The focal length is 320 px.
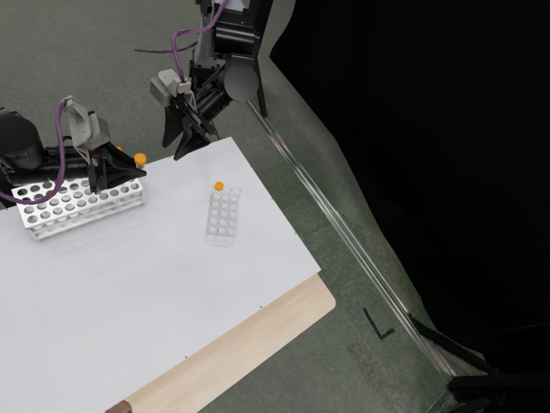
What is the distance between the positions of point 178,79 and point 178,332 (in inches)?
20.63

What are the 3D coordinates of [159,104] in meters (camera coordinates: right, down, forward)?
(-0.668, -0.591, 1.852)

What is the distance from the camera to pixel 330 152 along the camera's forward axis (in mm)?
2075

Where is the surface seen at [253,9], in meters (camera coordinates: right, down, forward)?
(-0.112, -1.009, 1.645)

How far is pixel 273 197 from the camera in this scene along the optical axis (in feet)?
5.826

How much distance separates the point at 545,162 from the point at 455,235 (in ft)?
1.418

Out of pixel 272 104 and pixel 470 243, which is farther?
pixel 272 104

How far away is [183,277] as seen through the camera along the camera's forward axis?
30.31 inches

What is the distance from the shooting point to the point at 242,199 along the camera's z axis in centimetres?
92.0

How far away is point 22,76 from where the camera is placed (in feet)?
5.490

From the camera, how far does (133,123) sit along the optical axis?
1738 mm

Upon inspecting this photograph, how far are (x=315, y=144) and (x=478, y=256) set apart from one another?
45.49 inches

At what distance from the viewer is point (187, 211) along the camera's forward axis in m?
0.856

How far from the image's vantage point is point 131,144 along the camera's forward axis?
1.673m

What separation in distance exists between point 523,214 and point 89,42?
234.0cm

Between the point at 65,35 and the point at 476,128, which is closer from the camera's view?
the point at 476,128

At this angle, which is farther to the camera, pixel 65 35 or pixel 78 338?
pixel 65 35

